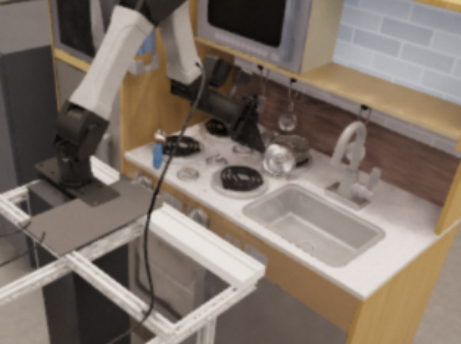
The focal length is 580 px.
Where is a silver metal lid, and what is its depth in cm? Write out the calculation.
Location: (282, 155)
Endpoints: (269, 176), (286, 142)
Apparent size = √((286 − 269)² + (176 − 142)²) = 38 px
Physical size ≈ 8.6 cm
Depth = focal length × physical size / apparent size = 580 × 8.6 / 38 = 131.3 cm
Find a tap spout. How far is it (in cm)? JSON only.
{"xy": [351, 131], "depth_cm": 114.5}
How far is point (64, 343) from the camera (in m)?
1.347
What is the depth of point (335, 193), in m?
1.288
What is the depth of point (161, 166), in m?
1.381
